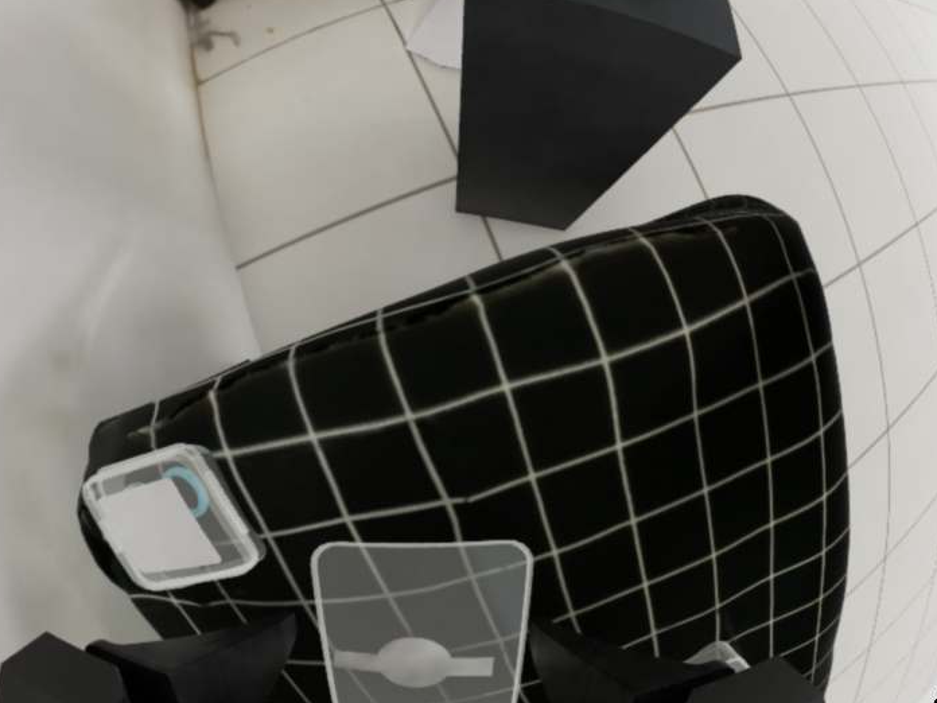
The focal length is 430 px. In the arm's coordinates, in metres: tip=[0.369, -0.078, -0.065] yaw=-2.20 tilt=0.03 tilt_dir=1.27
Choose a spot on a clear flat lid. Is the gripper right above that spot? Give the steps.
Clear flat lid: pixel (385, 626)
Going straight down, the gripper lands at: (413, 610)
Offset right in the picture ≈ -0.012 m
Offset up in the picture ≈ -0.010 m
Picture right, in the arm's axes = (cos(yaw), sin(yaw)) = (cos(-2.20), sin(-2.20)) = (-0.589, -0.808)
Picture up, in the arm's axes = (-sin(yaw), cos(yaw)) = (0.808, -0.589)
Move = offset right × picture right + offset up × picture up = -0.012 × (-0.589, -0.808) + (-0.010) × (0.808, -0.589) = (-0.001, 0.016) m
New position = tip + move = (0.369, -0.078) + (-0.001, 0.016) = (0.368, -0.062) m
Length of the move = √((-0.001)² + 0.016²) = 0.016 m
Lined up (within 0.02 m)? 0.016 < 0.02, so yes
